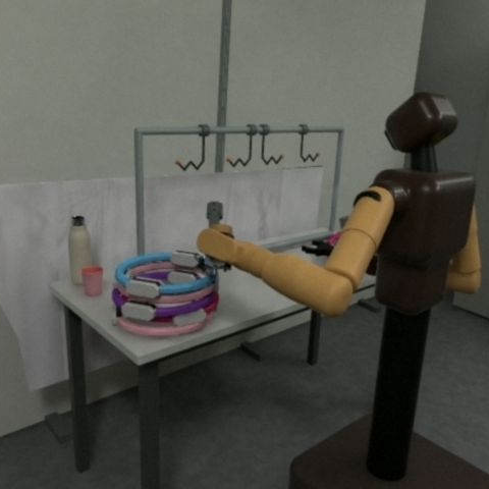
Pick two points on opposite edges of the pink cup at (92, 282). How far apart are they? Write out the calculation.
Physical span: about 9.8 cm
Edge pixels: (92, 266), (92, 296)
Span in pixels = 296 - 266 = 30 px
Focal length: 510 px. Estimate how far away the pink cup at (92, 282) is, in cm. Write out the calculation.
Depth = focal length * physical span / span in pixels = 510 * 9.8 / 30 = 166.6 cm
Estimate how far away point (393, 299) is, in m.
1.391
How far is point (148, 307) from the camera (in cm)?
131.2
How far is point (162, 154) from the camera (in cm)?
212.2
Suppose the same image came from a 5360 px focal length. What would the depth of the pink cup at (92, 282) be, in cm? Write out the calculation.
Depth = focal length * physical span / span in pixels = 5360 * 9.8 / 30 = 1750.9 cm
